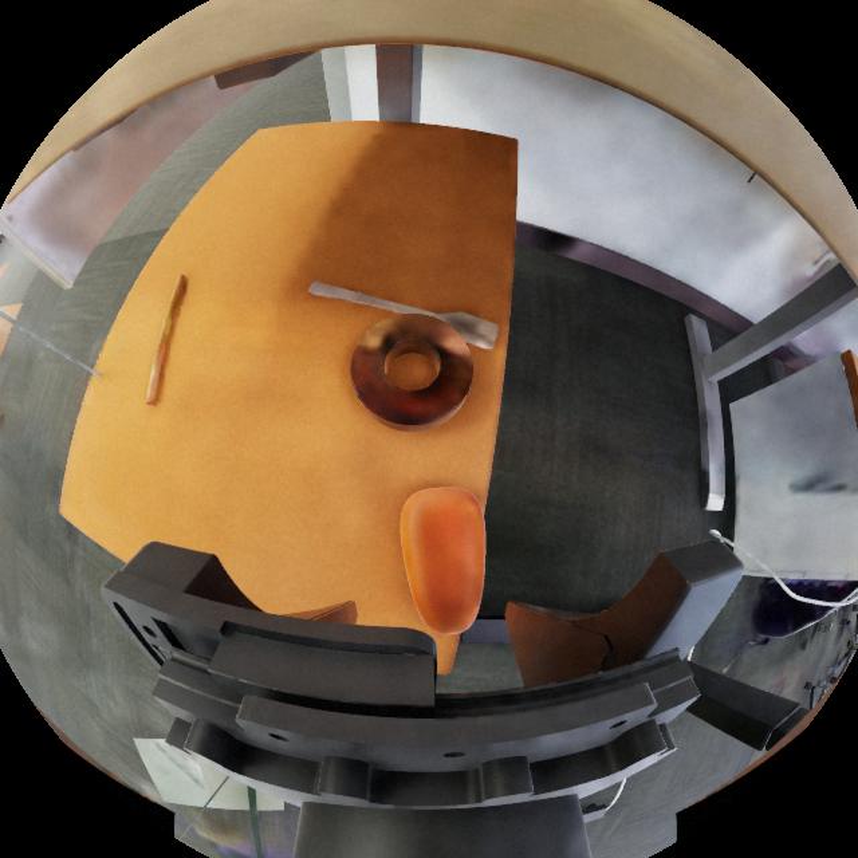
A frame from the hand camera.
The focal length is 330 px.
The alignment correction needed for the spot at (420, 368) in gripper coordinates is 6 millimetres to the left and 95 millimetres up.
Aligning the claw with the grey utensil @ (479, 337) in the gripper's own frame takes 35 millimetres to the right and 116 millimetres up.
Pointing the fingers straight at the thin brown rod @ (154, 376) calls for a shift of 225 millimetres to the left and 103 millimetres up.
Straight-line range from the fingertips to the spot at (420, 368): 150 millimetres.
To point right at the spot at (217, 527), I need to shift 144 millimetres to the left and 5 millimetres up.
